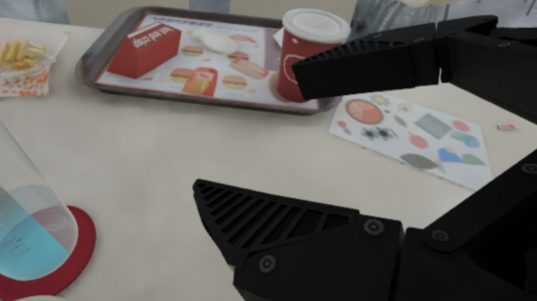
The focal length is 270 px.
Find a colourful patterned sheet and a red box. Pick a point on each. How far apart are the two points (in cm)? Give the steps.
Colourful patterned sheet: pixel (412, 129), depth ≈ 41.6 cm
Red box: pixel (147, 57), depth ≈ 45.4 cm
Difference in the image plane ≈ 43.4 cm
Depth difference = 45.4 − 41.6 = 3.8 cm
Total distance = √(difference in the image plane² + depth difference²) = √(43.4² + 3.8²) = 43.6 cm
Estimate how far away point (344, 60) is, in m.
0.156
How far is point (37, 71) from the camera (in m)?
0.437
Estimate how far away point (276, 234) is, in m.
0.077
